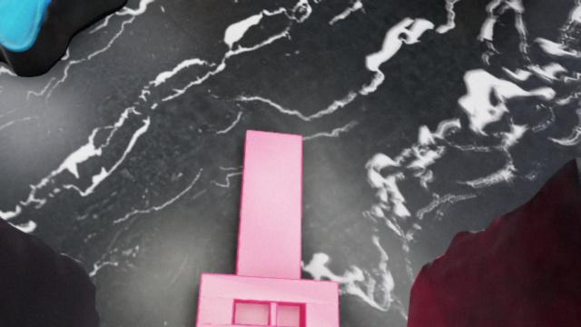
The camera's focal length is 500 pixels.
**Does the TCP fall short of the point at 448,155 after 7 centimetres along its heading? (Y/N)**
Y.

**How far in front of the tool tip does the point at 337,99 sit along the gripper's pointing direction, ignoring sideways offset? Measure in centimetres. Use a full sentence.**
The fingertips would come level with the point at 337,99 after a forward move of 16.7 centimetres.

**Which side of the fingers is the point at 494,52 on, and how far over? Measure in centimetres. Use a full sentence.**
Measured sideways from the fingers, the position of the point at 494,52 is 12.0 centimetres right.

